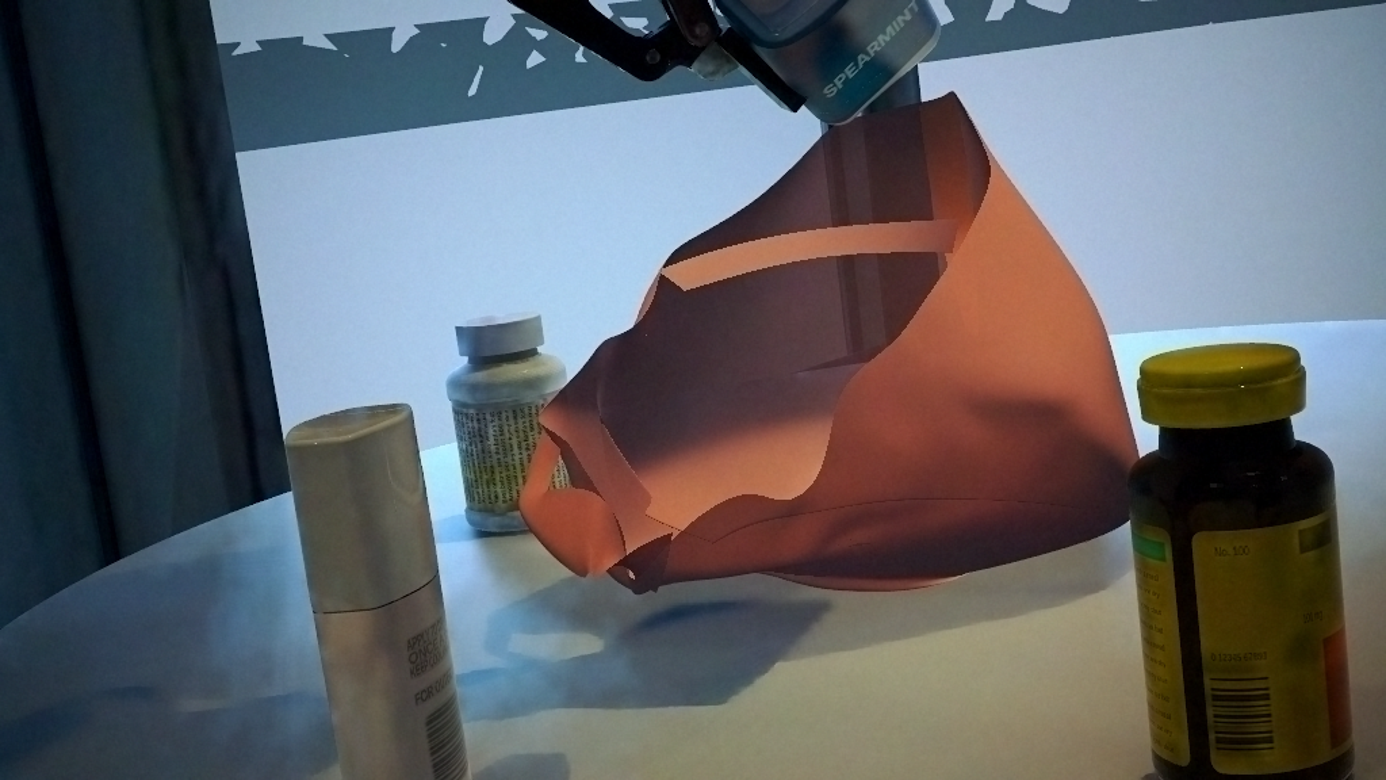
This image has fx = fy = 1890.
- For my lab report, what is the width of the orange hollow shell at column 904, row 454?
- 0.212 m
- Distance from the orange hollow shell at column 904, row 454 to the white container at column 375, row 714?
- 0.226 m
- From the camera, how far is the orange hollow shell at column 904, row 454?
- 0.625 m
